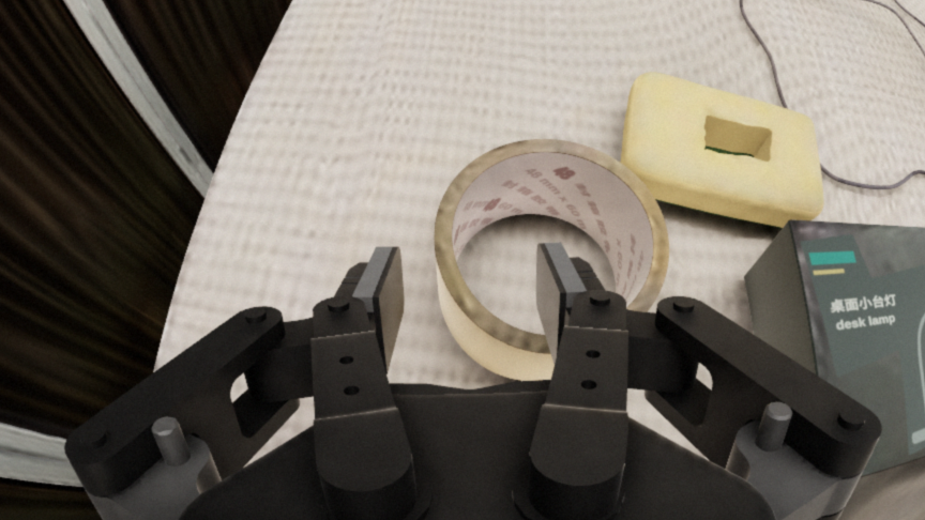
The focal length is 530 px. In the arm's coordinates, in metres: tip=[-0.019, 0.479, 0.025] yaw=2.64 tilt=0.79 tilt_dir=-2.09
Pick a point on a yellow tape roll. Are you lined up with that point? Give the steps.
Yellow tape roll: pixel (512, 189)
Spot straight below the gripper: (468, 308)
Offset right in the image ≈ 0.020 m
Offset up in the image ≈ 0.063 m
Image right, in the arm's axes = (cos(yaw), sin(yaw)) = (cos(2.64), sin(2.64)) = (-0.877, 0.481)
Image up, in the arm's axes = (-sin(yaw), cos(yaw)) = (-0.481, -0.877)
Move = offset right × image right + offset up × image up = 0.020 × (-0.877, 0.481) + 0.063 × (-0.481, -0.877) = (-0.048, -0.046) m
Target = tip + move = (-0.019, 0.479) + (-0.048, -0.046) = (-0.067, 0.433) m
Length of the move = √((-0.048)² + (-0.046)²) = 0.066 m
Lined up (within 0.02 m)? 0.066 ≥ 0.02, so no
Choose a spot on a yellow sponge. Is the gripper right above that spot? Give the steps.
Yellow sponge: pixel (730, 178)
Spot straight below the gripper: (468, 308)
Offset right in the image ≈ 0.128 m
Offset up in the image ≈ 0.066 m
Image right, in the arm's axes = (cos(yaw), sin(yaw)) = (cos(2.64), sin(2.64)) = (-0.877, 0.481)
Image up, in the arm's axes = (-sin(yaw), cos(yaw)) = (-0.481, -0.877)
Move = offset right × image right + offset up × image up = 0.128 × (-0.877, 0.481) + 0.066 × (-0.481, -0.877) = (-0.144, 0.004) m
Target = tip + move = (-0.019, 0.479) + (-0.144, 0.004) = (-0.163, 0.483) m
Length of the move = √((-0.144)² + 0.004²) = 0.144 m
Lined up (within 0.02 m)? 0.144 ≥ 0.02, so no
